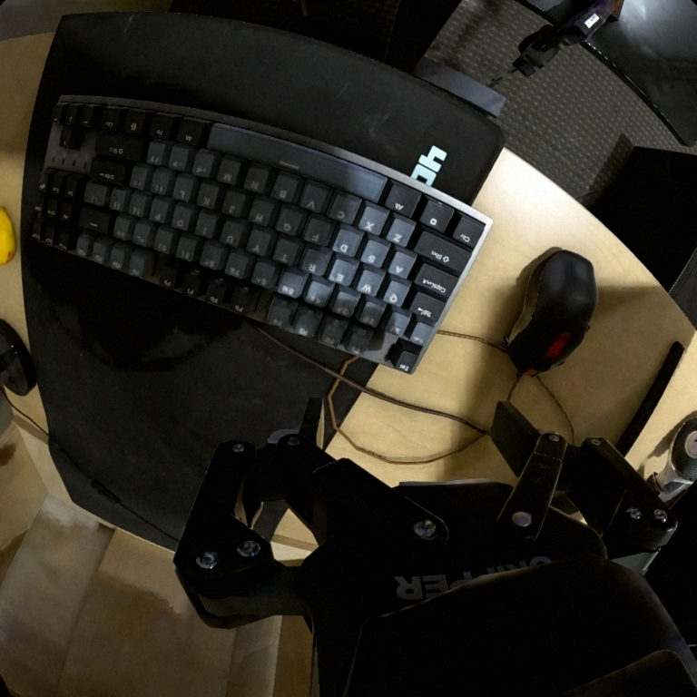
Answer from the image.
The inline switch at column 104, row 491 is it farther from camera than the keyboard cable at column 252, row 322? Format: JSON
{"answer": true}
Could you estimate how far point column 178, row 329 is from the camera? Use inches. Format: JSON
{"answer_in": 10.9}
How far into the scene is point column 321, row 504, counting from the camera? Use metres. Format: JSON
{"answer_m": 0.092}
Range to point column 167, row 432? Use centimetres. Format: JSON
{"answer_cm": 35.3}
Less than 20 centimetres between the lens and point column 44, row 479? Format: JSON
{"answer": false}
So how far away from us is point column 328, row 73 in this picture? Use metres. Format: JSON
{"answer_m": 0.170}
